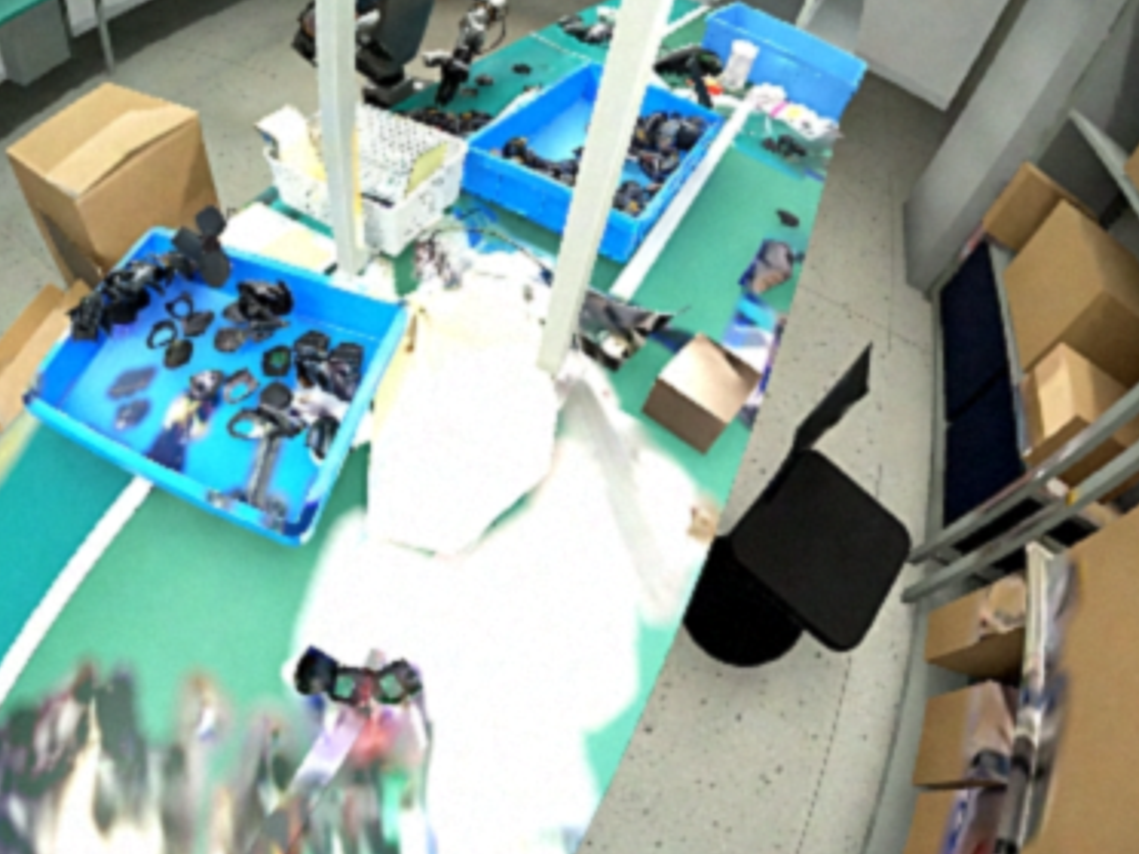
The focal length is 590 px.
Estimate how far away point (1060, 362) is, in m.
1.320
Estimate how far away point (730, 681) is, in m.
1.376
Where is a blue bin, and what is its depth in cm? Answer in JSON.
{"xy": [139, 436], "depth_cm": 67.5}
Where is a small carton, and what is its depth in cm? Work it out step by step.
Location: (708, 399)
Opposite edges: (670, 433), (728, 350)
Apparent size = sqrt((728 - 670)^2 + (433 - 350)^2) = 101 px
Actual size: about 15.8 cm
Distance from the camera = focal length * actual size / apparent size = 590 * 15.8 / 101 = 92.3 cm
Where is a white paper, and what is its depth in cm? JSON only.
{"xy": [454, 408], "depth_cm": 84.2}
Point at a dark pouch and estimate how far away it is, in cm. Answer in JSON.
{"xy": [598, 322], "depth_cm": 92.3}
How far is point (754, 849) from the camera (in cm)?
108.8
